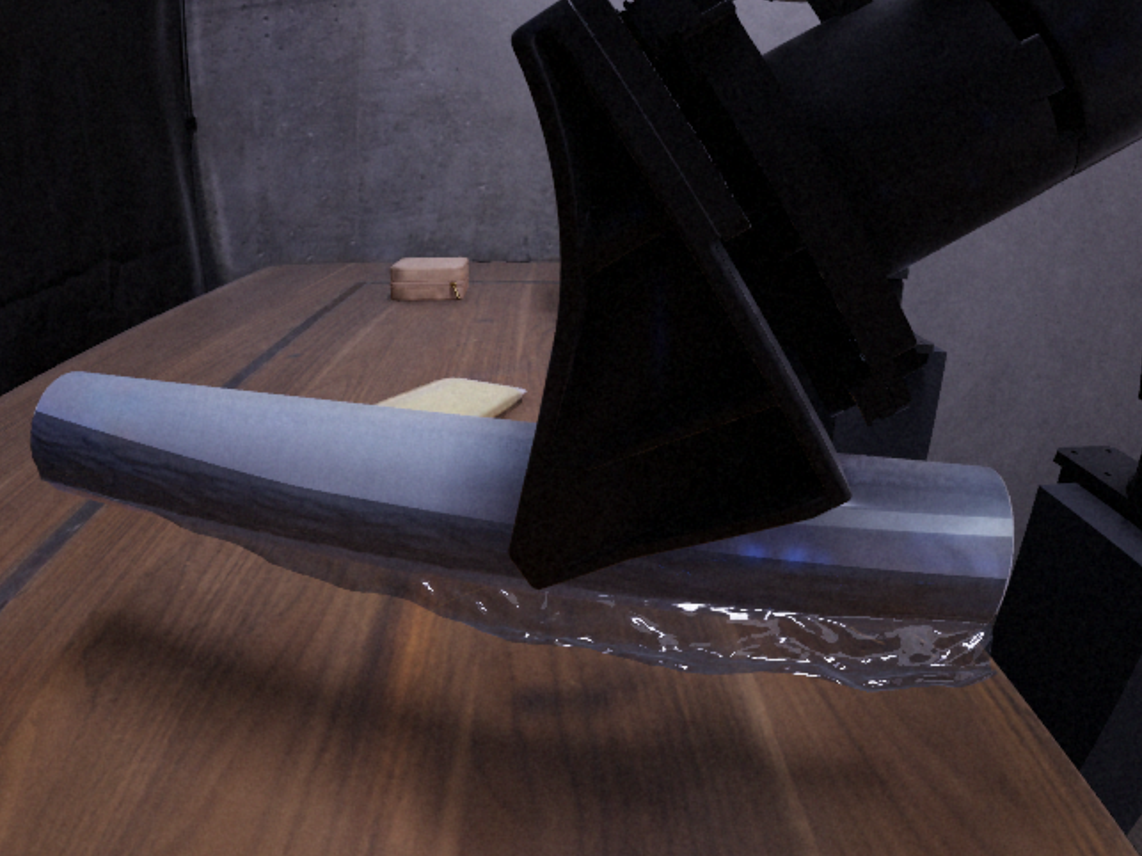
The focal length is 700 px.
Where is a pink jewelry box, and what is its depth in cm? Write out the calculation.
Location: (416, 276)
Endpoints: (390, 279), (468, 279)
Size in the image = 468 − 390 = 78 px
Actual size ≈ 10.6 cm
Depth = focal length × actual size / size in the image = 700 × 10.6 / 78 = 95.1 cm
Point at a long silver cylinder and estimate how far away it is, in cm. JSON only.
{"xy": [368, 485], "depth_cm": 16.9}
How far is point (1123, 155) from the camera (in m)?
1.26
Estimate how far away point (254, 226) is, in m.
1.20
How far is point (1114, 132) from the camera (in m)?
0.11
